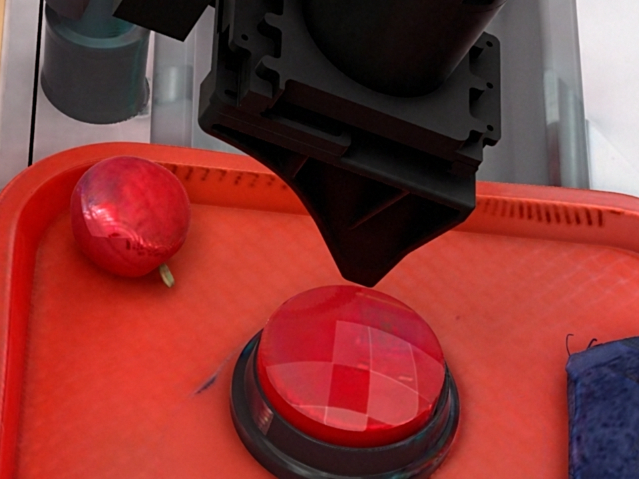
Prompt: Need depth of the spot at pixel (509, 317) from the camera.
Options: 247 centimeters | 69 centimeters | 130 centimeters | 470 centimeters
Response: 130 centimeters

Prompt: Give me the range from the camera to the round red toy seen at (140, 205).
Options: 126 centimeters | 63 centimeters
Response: 126 centimeters

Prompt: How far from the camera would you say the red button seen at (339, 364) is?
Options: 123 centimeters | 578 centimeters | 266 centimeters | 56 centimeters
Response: 123 centimeters

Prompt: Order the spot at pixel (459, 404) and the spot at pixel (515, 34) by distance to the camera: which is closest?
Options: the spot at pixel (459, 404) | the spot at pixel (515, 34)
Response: the spot at pixel (459, 404)

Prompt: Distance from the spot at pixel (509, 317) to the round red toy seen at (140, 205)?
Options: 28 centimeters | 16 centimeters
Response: 16 centimeters

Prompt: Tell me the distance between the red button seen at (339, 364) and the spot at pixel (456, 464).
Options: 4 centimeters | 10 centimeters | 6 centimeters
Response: 6 centimeters

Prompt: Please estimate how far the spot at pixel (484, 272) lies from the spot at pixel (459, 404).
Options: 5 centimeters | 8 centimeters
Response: 8 centimeters

